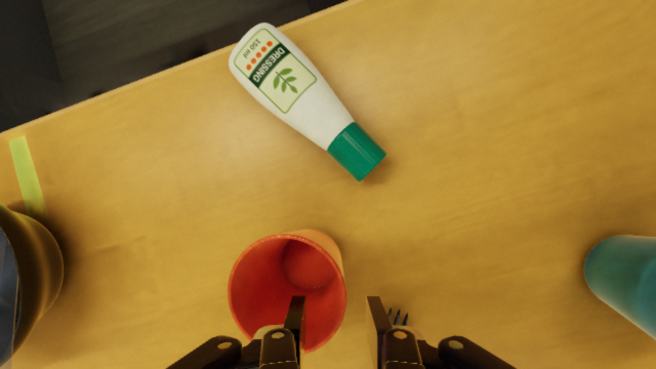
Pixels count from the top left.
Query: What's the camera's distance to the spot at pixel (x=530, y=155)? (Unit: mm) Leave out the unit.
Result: 243
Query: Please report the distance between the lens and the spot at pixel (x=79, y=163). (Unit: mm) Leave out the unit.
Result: 299
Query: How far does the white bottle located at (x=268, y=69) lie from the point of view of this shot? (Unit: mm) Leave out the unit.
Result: 227
